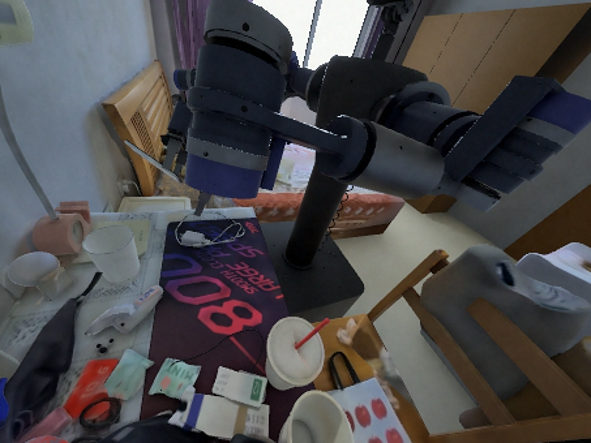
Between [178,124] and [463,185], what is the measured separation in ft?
2.011

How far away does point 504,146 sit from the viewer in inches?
11.42

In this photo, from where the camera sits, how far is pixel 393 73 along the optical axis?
0.474 m

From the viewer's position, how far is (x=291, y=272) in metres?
1.026

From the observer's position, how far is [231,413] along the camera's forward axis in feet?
1.077

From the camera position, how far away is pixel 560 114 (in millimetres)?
258

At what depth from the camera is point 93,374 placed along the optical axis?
325 millimetres

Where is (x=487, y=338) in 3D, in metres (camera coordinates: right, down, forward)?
(0.494, 0.302, 0.588)

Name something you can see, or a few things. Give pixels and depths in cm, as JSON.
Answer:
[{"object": "cup", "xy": [304, 357], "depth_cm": 34.3}, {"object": "small white packet", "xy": [225, 381], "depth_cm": 35.3}, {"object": "dark mouse mat", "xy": [238, 284], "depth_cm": 52.7}, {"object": "desk lamp", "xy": [8, 18], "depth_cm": 25.8}]

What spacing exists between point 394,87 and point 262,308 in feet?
2.082

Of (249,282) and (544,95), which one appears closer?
(544,95)

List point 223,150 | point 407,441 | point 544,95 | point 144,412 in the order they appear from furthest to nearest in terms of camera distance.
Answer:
point 407,441
point 144,412
point 544,95
point 223,150

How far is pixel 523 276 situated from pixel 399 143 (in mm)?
556

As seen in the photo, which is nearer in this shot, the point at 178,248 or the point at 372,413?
the point at 178,248

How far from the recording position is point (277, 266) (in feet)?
3.381

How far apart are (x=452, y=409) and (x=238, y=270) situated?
55.46 inches

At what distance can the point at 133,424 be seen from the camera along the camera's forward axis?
11.34 inches

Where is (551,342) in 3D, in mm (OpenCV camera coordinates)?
(554, 262, 506)
